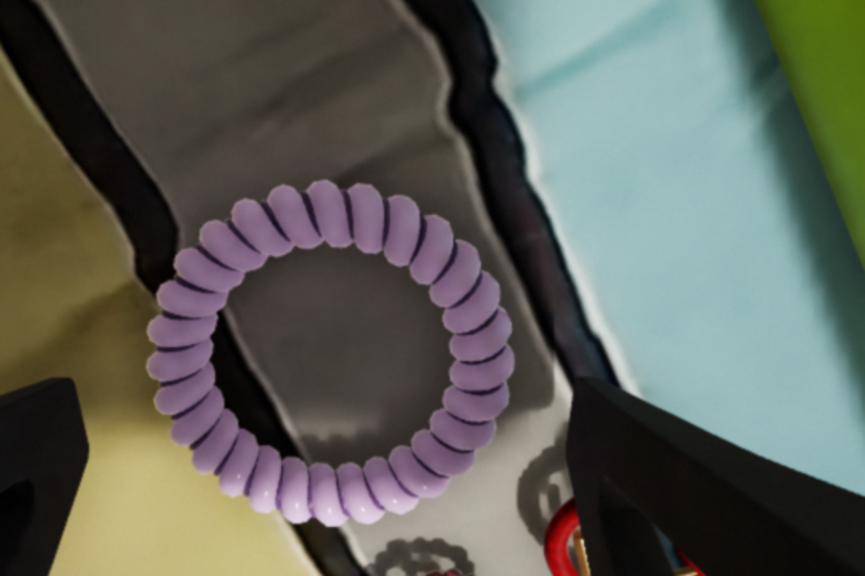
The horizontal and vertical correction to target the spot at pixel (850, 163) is 7.1 centimeters to the right and 3.6 centimeters up.
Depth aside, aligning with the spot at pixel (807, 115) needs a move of 6.8 centimeters to the right and 4.1 centimeters up.
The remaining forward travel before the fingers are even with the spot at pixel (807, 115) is 1.4 centimeters.
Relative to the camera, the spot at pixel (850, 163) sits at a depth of 8.8 centimeters.
